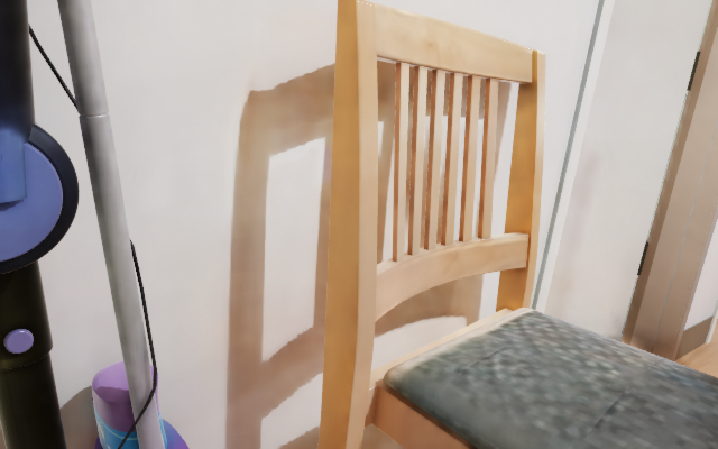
> Which sits in front relative to the camera, the wooden chair at pixel 590,400 or the mop at pixel 112,393?
The mop
> In this image, which is closer: the spot at 214,7 or the spot at 27,209?
The spot at 27,209
> So is the spot at 568,162 further from the camera than 0.56 metres, would you say? Return a boolean.
True
> From this vantage point, how far off is the spot at 189,174? No need to be exact.
0.63 metres
> Which has the larger depth value, the spot at 629,228 or the spot at 433,401?
The spot at 629,228
> Where along the depth axis is the spot at 331,274, counting from the camera? No need to be exact.
0.63 metres
